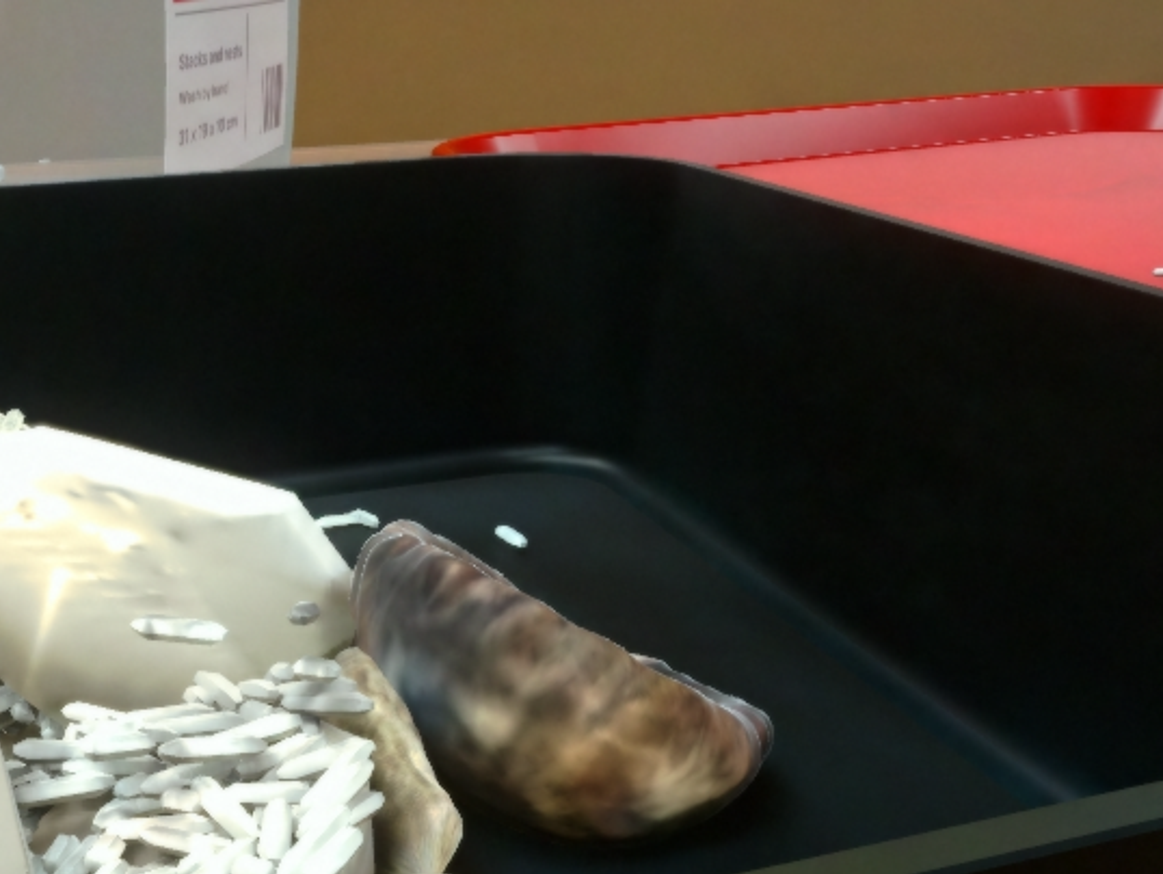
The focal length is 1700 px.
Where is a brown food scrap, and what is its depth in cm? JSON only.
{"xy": [580, 702], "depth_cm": 13.0}
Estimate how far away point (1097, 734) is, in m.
0.141
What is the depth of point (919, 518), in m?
0.166
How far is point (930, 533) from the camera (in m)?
0.164
